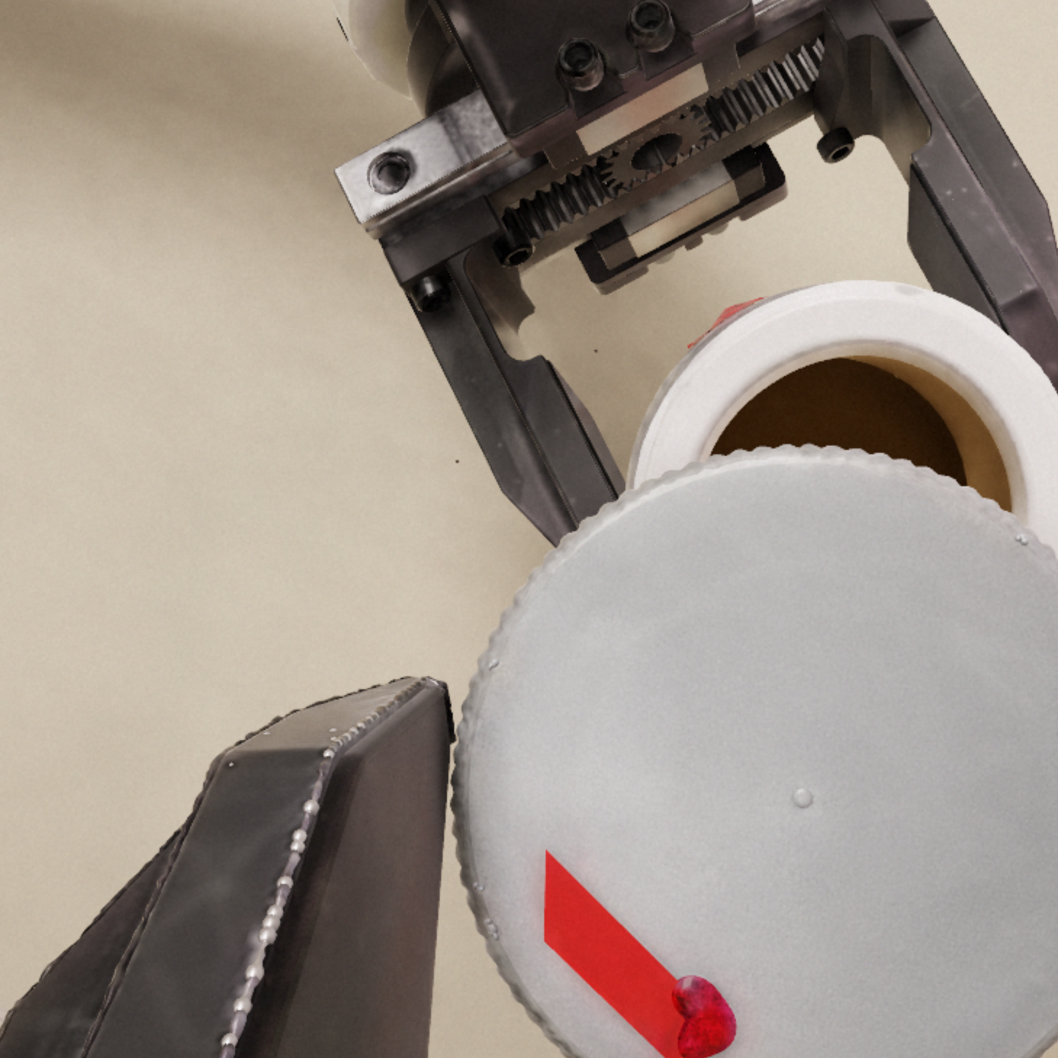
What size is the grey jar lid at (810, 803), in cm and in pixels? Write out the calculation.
Real span: about 4.9 cm
Edges: (555, 548), (1052, 1045)
Span in the image = sqrt((1052 - 555)^2 + (1045 - 548)^2) = 703 px
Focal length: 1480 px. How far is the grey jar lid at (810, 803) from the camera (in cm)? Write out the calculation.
Distance from the camera = focal length * real span / span in the image = 1480 * 4.9 / 703 = 10.3 cm
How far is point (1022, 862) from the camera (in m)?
0.103
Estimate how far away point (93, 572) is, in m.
0.257
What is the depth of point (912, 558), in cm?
10.4
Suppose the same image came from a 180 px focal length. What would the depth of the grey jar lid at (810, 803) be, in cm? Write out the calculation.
Distance from the camera = focal length * real span / span in the image = 180 * 4.9 / 703 = 1.3 cm
